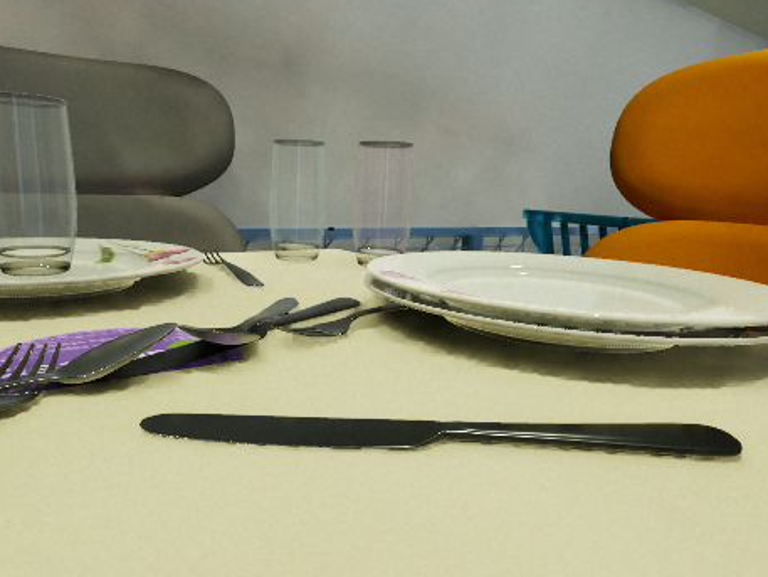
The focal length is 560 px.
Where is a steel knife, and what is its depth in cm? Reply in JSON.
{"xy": [276, 431], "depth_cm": 20.0}
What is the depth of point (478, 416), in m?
0.23
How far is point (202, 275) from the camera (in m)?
0.54
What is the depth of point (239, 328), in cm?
31.7
